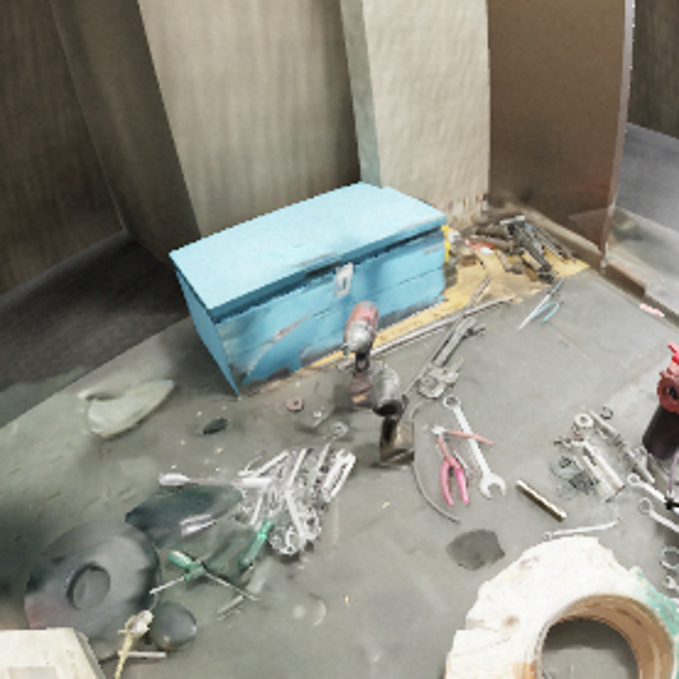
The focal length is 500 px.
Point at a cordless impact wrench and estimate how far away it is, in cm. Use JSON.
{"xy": [361, 319], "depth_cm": 125.5}
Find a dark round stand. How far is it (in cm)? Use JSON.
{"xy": [667, 444], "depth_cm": 109.4}
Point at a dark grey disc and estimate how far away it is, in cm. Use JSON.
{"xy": [52, 594], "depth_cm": 106.0}
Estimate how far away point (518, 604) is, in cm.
82.6
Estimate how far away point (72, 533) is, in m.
1.191
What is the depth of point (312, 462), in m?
1.292
